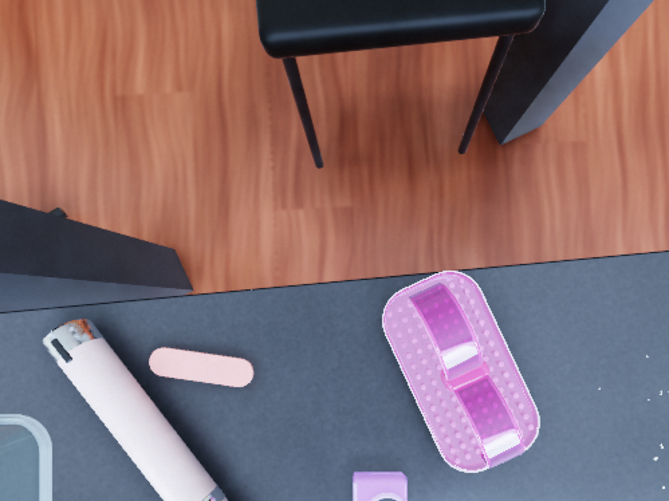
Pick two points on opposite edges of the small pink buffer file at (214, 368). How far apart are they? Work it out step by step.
Actual span ≈ 4.9 cm
Opposite edges: (150, 359), (253, 374)
Span in the image = √((253 − 150)² + (374 − 359)²) = 104 px
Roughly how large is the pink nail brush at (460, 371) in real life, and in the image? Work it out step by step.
Actual span ≈ 7.5 cm
Opposite edges: (419, 281), (502, 461)
Span in the image = √((502 − 419)² + (461 − 281)²) = 198 px
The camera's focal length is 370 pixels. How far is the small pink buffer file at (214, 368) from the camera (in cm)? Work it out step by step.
Depth = focal length × actual span ÷ span in the image = 370 × 4.9 ÷ 104 = 17.4 cm
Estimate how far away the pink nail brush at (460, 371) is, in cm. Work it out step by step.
Depth = focal length × actual span ÷ span in the image = 370 × 7.5 ÷ 198 = 14.0 cm
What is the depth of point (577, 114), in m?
0.923
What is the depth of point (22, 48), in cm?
94.3
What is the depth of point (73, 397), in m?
0.177
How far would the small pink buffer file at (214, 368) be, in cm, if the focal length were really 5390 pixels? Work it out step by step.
Depth = focal length × actual span ÷ span in the image = 5390 × 4.9 ÷ 104 = 254.0 cm
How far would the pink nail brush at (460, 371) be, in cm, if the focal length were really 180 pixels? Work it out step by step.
Depth = focal length × actual span ÷ span in the image = 180 × 7.5 ÷ 198 = 6.8 cm
